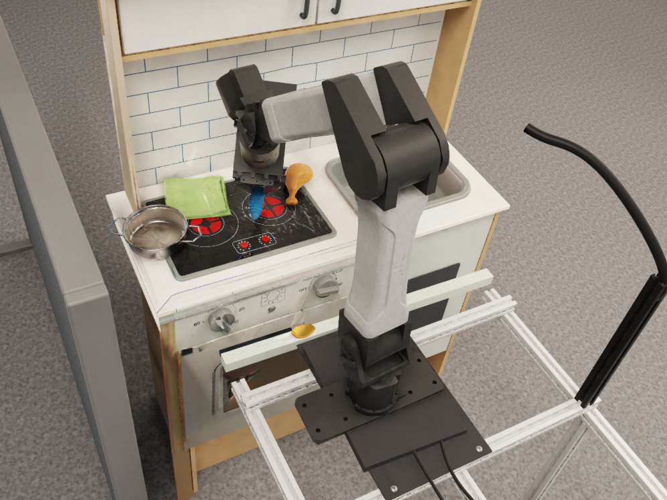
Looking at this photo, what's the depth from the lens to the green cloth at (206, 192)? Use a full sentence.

The green cloth at (206, 192) has a depth from the camera of 121 cm.

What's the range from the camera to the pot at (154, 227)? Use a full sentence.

From the look of it, the pot at (154, 227) is 115 cm from the camera.

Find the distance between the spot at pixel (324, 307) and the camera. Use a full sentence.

The spot at pixel (324, 307) has a depth from the camera of 123 cm.

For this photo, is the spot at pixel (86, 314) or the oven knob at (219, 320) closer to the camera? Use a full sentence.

Weighing the spot at pixel (86, 314) against the oven knob at (219, 320) for camera distance, the nearer is the spot at pixel (86, 314).

